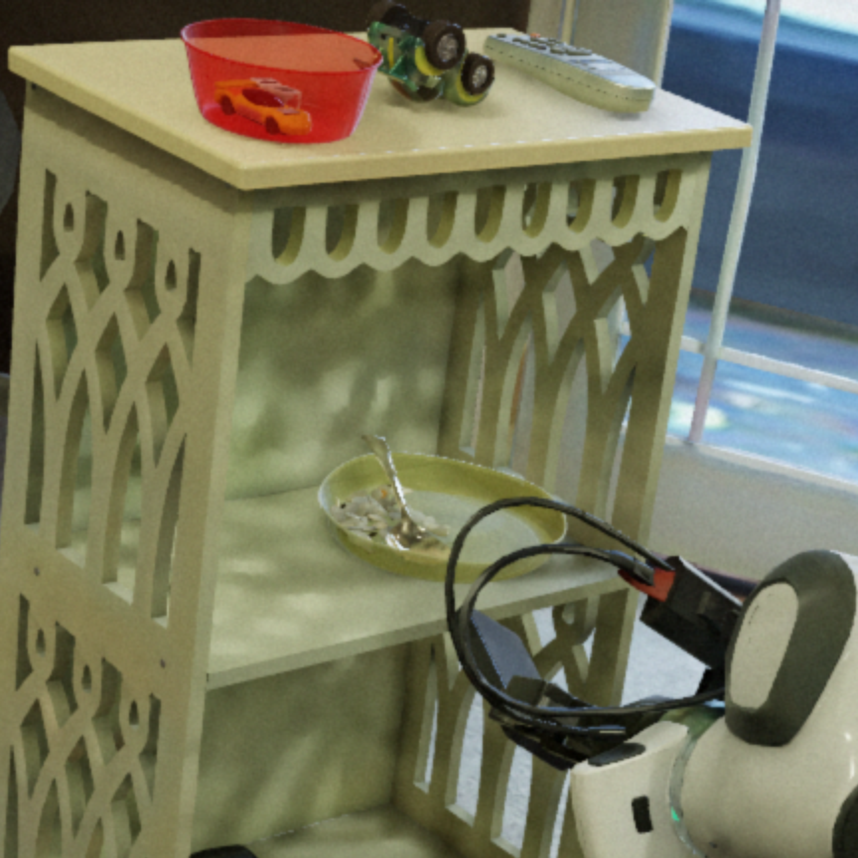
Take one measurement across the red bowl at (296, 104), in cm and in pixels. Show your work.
Real span ~ 10.6 cm
Opposite edges: (188, 68), (369, 94)
Apparent span = sqrt((369 - 188)**2 + (94 - 68)**2) = 183 px
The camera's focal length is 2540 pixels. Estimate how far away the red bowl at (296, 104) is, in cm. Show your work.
Distance from the camera = focal length * real span / apparent span = 2540 * 10.6 / 183 = 147.1 cm
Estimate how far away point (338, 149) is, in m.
1.499
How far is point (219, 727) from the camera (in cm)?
195.5
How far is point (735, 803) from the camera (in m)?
1.338
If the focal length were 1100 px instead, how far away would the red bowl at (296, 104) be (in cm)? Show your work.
Distance from the camera = focal length * real span / apparent span = 1100 * 10.6 / 183 = 63.7 cm
